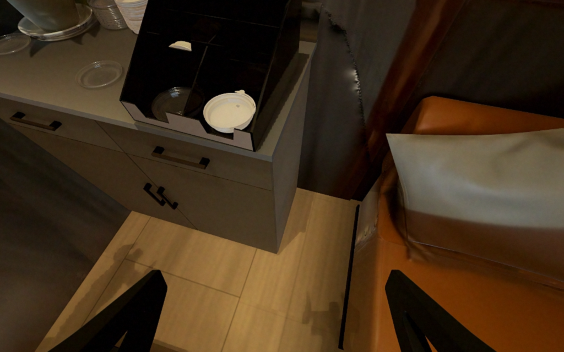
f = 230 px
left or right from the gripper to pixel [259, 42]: Left
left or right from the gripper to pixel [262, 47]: Left
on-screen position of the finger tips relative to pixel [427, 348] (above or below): Above
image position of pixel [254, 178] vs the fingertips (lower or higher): Higher
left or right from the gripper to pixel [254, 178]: Left
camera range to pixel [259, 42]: 16.6in
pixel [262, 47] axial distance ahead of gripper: 16.8in
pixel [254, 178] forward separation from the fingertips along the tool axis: 14.4in
